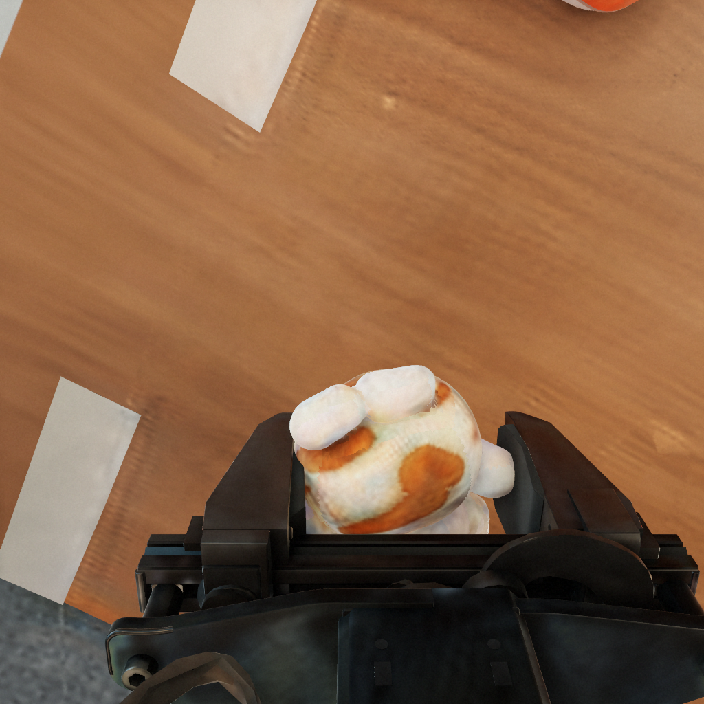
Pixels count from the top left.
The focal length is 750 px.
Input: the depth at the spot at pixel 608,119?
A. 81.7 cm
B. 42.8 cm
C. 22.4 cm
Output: C. 22.4 cm
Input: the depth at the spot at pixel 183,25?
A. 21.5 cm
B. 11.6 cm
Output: A. 21.5 cm
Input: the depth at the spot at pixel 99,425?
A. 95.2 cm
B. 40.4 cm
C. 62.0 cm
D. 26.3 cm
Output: D. 26.3 cm
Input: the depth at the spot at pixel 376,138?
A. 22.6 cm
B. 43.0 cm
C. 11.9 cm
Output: A. 22.6 cm
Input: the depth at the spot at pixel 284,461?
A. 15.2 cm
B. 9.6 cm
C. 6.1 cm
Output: A. 15.2 cm
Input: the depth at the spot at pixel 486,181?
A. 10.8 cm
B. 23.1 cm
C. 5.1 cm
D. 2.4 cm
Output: B. 23.1 cm
